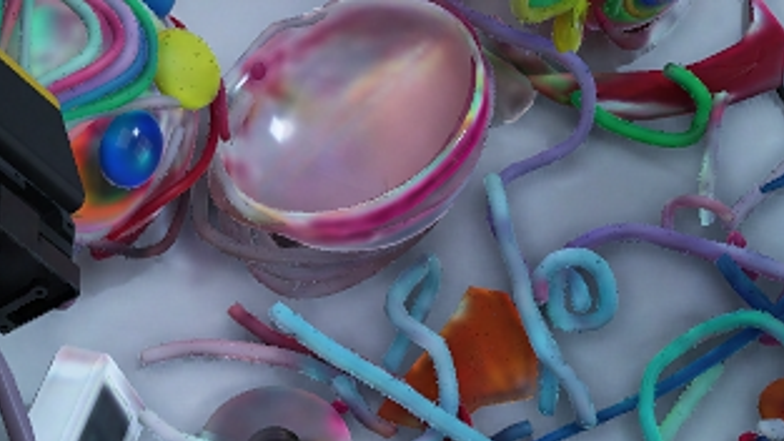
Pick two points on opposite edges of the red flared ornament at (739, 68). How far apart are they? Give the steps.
Actual size: about 3.9 cm
Edges: (711, 97), (781, 27)
Size in pixels = sqrt((781 - 711)^2 + (97 - 27)^2) = 99 px
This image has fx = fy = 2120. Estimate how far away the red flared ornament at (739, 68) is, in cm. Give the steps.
Distance = focal length * actual size / size in pixels = 2120 * 3.9 / 99 = 83.5 cm
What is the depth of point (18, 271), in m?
0.670
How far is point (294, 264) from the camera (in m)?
0.795
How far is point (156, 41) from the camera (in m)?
0.753
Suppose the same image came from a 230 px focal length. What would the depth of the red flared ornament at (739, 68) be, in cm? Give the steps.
Distance = focal length * actual size / size in pixels = 230 * 3.9 / 99 = 9.1 cm
